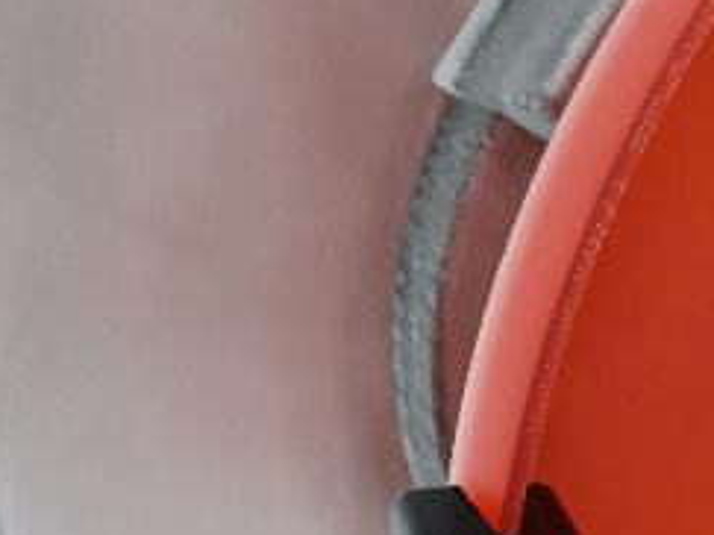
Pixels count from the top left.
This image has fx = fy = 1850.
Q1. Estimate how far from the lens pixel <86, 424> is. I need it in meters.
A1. 0.234 m

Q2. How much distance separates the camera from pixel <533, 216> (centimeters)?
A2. 16.1 cm

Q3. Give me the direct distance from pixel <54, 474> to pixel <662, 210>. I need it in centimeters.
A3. 9.3 cm

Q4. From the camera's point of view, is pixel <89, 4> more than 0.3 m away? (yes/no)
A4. No

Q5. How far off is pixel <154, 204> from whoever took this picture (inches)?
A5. 9.1 in

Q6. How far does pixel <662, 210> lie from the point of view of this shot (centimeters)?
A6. 17.8 cm

